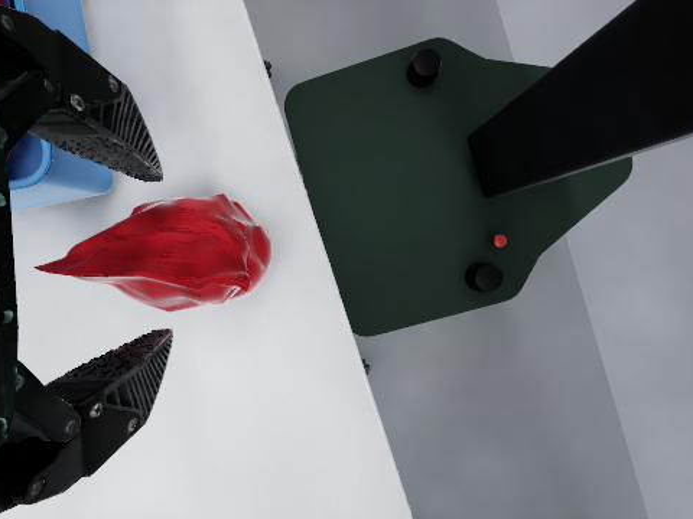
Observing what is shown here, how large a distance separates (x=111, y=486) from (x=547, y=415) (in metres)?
1.242

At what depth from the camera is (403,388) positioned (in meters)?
1.065

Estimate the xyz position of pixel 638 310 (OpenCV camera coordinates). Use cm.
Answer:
(89.1, 16.0, 110.8)

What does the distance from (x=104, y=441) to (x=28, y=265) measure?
0.744 ft

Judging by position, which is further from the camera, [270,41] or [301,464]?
[270,41]

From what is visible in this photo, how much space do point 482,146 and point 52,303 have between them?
2.411 feet

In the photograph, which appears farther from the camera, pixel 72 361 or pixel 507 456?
pixel 507 456

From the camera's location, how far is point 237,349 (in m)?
0.239

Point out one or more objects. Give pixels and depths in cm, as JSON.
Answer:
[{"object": "red bag", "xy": [198, 265], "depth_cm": 14.9}]

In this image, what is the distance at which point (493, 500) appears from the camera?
1.101m

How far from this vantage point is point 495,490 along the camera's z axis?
3.610 ft

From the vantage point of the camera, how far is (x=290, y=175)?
0.785 ft

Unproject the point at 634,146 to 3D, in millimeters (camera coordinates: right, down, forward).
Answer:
(321, -129, 404)

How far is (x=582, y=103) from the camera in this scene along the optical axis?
44.4 centimetres

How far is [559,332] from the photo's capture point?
1093mm

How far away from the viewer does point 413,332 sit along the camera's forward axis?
3.478 ft

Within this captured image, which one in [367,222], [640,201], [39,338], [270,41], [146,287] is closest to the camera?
[146,287]

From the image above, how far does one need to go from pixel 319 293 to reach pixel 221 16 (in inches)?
9.14
